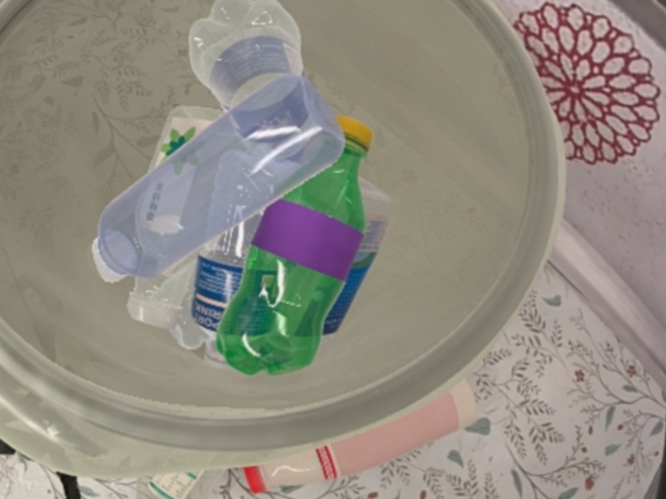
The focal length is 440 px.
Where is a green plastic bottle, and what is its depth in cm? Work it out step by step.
Position in the image: (317, 236)
Endpoints: (251, 241), (346, 278)
Size in the image = sqrt((346 - 251)**2 + (278 - 241)**2) = 102 px
Physical size ~ 5.8 cm
Depth = focal length * physical size / size in the image = 440 * 5.8 / 102 = 25.0 cm
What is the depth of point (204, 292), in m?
0.29
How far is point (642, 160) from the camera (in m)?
0.32
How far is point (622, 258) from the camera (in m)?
0.41
